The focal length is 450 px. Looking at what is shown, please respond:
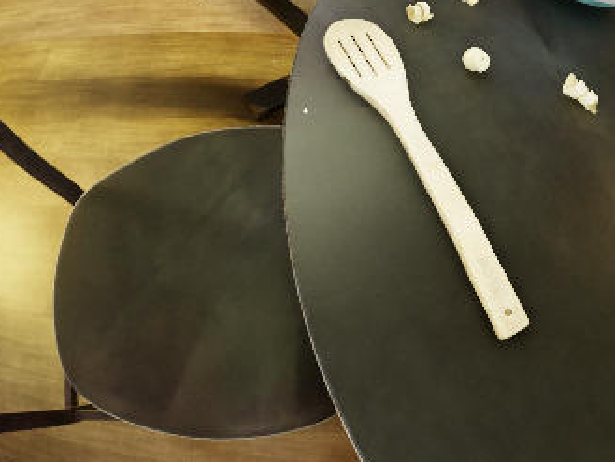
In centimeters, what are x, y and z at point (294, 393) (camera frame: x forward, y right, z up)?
(53.6, -1.7, -20.4)

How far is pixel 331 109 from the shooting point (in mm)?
356

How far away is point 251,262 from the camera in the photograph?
599 millimetres

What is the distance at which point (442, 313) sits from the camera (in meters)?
0.30

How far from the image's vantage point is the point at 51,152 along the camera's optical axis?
3.984 ft

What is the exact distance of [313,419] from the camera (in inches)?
20.93

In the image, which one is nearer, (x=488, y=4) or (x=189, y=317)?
(x=488, y=4)

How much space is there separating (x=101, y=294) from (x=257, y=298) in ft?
0.73

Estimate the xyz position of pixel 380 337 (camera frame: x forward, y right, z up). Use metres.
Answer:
(0.293, 0.049, -0.072)

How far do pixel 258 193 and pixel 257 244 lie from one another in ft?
0.25

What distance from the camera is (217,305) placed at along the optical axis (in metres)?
0.58

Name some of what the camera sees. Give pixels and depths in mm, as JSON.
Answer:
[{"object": "wooden spatula", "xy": [397, 107], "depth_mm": 344}]

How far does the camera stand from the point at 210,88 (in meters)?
1.29

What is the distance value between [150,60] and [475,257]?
1.34 m

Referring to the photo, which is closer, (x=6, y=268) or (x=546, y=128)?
(x=546, y=128)

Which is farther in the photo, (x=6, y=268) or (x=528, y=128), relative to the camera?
(x=6, y=268)

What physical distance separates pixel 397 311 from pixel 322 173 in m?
0.12

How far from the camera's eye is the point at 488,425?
0.887 ft
